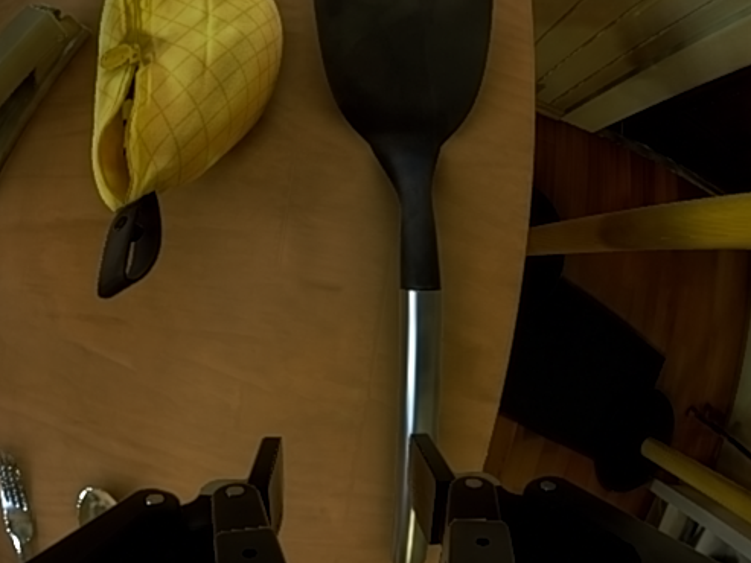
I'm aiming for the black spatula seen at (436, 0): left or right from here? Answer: Right!
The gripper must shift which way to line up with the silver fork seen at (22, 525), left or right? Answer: I'm going with left.
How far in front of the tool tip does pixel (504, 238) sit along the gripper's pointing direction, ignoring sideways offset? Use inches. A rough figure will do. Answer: Approximately 3 inches.
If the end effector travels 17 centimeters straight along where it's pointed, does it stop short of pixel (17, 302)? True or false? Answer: false
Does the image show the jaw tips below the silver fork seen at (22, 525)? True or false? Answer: False.
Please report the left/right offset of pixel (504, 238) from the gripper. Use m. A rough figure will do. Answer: For pixel (504, 238): 0.09 meters to the right.
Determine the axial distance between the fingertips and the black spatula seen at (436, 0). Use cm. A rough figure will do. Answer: Close to 4 centimeters.
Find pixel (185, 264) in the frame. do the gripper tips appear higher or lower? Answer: In the frame, the gripper tips appear lower than pixel (185, 264).
